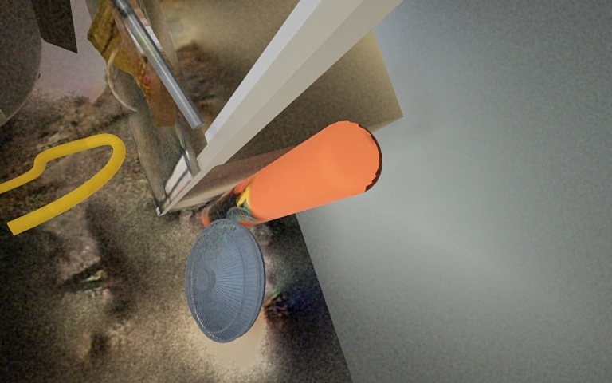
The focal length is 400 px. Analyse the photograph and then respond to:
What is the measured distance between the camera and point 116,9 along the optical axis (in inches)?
22.48

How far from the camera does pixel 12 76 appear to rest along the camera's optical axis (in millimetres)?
828

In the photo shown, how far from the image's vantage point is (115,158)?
606mm

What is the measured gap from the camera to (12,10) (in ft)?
2.35

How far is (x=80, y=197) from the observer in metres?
0.55

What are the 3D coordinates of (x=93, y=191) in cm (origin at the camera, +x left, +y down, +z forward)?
(30.3, -0.1, 56.5)

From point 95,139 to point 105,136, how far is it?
0.055ft

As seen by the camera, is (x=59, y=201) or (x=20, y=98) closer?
(x=59, y=201)

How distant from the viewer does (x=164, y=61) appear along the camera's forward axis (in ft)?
1.90

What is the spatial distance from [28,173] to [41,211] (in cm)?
33.7

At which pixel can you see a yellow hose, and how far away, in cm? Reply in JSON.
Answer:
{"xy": [70, 199], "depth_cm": 53.9}

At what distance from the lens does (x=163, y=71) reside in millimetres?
574

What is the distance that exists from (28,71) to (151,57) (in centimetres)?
52.2

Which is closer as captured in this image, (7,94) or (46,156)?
(46,156)

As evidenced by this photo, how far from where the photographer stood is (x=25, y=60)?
85.9 centimetres

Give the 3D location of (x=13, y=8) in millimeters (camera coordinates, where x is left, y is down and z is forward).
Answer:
(531, -332, 719)

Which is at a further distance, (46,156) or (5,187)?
(5,187)

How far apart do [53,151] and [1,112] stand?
0.38 m
